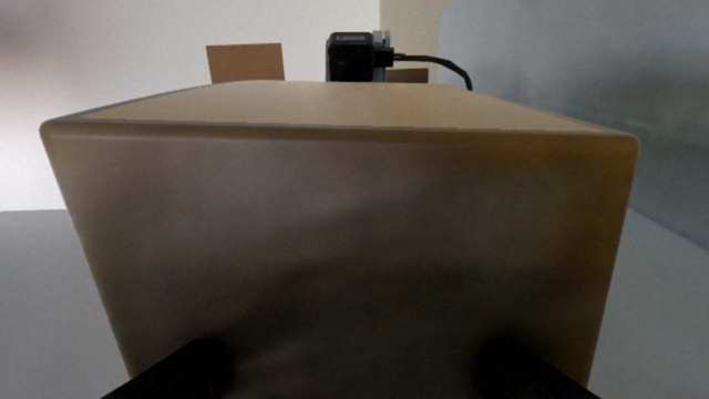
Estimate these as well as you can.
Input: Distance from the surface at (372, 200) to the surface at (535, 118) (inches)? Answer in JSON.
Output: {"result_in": 2.1}
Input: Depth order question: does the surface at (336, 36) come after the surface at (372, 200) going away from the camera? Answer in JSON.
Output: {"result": true}
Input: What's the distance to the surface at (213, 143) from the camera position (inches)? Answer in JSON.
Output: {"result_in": 2.8}
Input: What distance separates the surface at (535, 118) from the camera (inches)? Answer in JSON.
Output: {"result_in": 3.7}
